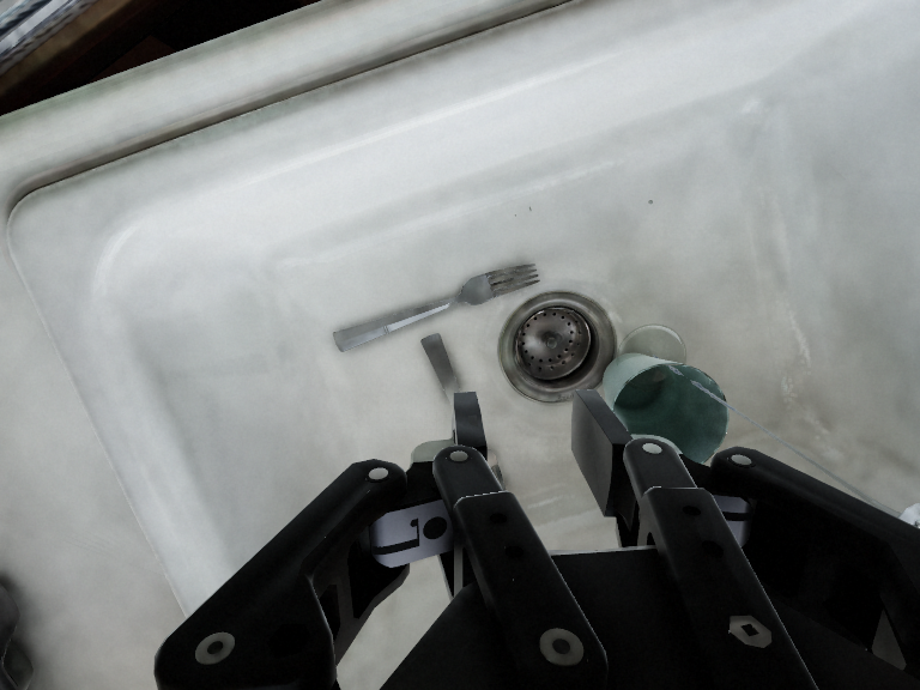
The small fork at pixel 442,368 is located 35.4 centimeters from the end effector's fingertips.
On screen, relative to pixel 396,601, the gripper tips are higher.
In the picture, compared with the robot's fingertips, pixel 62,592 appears lower.
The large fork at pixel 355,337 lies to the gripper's left.
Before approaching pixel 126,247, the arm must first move 20.3 centimeters to the left and 3.4 centimeters up.
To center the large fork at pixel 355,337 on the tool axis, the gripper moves 9.9 centimeters to the left and 7.5 centimeters down.
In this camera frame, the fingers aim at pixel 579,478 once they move down.
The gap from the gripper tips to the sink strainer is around 40.4 centimeters.
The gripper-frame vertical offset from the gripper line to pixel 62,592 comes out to 20.4 centimeters down.
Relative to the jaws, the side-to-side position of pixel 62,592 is 28.7 centimeters to the left.
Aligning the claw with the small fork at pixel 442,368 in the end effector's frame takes 1.5 centimeters to the left and 10.6 centimeters down.
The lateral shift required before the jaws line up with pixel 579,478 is 12.4 centimeters to the right.
